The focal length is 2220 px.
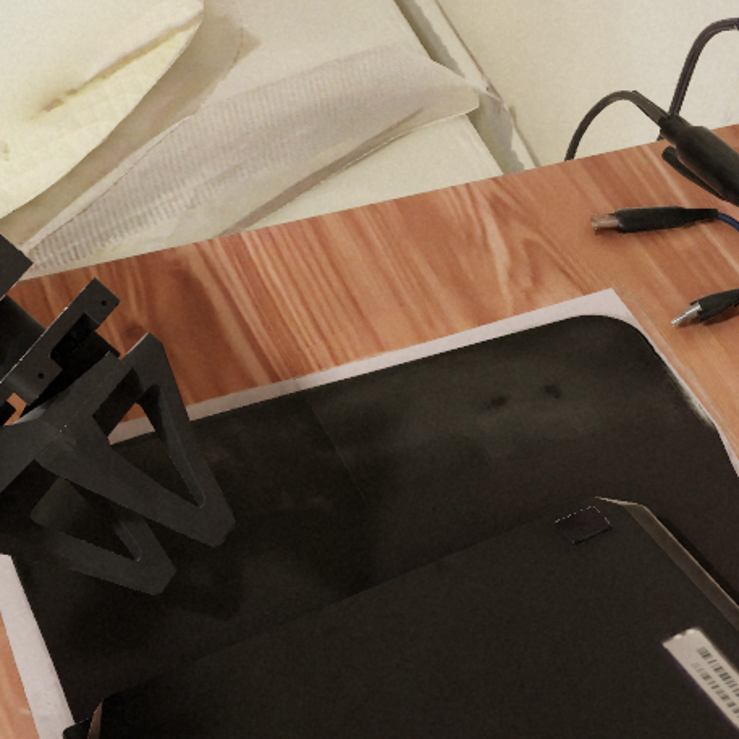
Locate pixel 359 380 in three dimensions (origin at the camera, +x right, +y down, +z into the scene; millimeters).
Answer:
(-4, 5, 1016)

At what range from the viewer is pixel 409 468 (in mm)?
972

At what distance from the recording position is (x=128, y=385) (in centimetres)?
82.4

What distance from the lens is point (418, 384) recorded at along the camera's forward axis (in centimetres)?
101.4

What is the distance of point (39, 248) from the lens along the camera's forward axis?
1.59m

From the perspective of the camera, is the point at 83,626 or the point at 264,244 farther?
the point at 264,244

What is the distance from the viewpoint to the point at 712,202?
1122mm

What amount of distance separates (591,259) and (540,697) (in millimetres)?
308

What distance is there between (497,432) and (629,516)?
0.318 feet

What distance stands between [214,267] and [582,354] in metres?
0.19

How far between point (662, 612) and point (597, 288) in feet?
0.79

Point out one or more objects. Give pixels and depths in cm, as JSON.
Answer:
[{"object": "white cushion", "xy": [54, 46], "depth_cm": 165.3}]

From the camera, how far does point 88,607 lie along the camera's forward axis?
910mm

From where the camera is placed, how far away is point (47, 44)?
1654 millimetres

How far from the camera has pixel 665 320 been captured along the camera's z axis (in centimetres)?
105.2

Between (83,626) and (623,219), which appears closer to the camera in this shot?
(83,626)

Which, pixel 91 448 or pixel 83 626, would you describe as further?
pixel 83 626

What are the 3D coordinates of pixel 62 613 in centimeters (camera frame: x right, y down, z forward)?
(-12.6, 10.0, 90.8)
